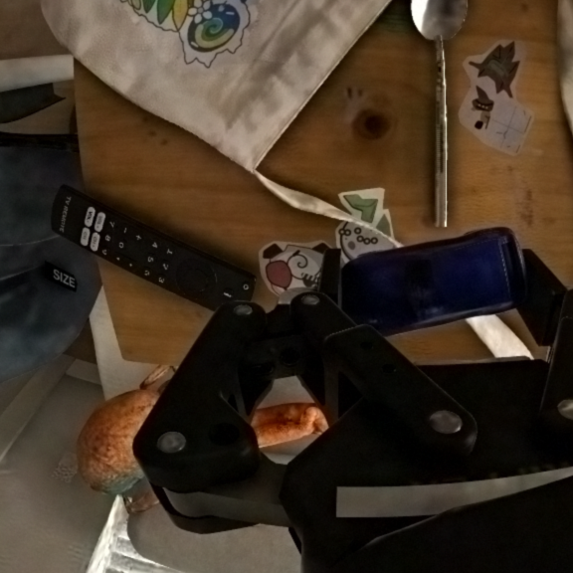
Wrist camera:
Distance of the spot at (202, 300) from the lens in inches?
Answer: 11.5 inches
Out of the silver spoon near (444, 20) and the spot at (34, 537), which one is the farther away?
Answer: the spot at (34, 537)
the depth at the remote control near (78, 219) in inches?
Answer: 11.0 inches
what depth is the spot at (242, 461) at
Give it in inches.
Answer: 3.0 inches
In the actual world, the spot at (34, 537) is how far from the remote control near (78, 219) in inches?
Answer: 47.7 inches
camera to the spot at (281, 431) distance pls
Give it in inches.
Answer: 33.5 inches
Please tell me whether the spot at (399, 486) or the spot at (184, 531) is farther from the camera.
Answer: the spot at (184, 531)
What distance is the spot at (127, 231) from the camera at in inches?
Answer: 10.9 inches
